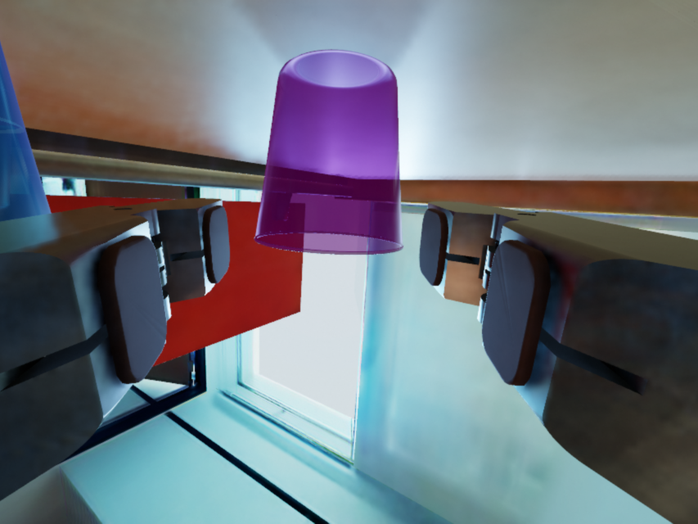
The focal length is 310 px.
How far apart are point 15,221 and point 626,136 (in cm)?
36.8

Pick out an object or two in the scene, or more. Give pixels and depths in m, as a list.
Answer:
- purple plastic cup (323, 144): 0.125 m

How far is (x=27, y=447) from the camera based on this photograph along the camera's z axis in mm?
44

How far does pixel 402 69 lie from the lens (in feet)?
0.49

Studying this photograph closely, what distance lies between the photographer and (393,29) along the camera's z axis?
114mm

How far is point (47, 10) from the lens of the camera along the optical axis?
0.345ft

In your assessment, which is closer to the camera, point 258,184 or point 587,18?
point 587,18

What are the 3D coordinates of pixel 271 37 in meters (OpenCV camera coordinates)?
(-0.032, -0.090, 0.121)

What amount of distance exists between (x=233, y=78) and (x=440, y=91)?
11.5 centimetres

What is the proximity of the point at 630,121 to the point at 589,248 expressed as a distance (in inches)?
9.59

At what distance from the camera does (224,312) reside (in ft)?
2.19

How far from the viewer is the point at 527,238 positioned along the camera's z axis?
0.224 ft

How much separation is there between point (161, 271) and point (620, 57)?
19.2 cm

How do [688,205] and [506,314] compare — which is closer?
[506,314]

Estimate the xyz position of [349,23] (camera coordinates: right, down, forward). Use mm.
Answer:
(-1, -86, 111)

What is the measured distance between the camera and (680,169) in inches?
16.95

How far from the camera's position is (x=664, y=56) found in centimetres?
13.1

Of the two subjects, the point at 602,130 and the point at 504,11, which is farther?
the point at 602,130
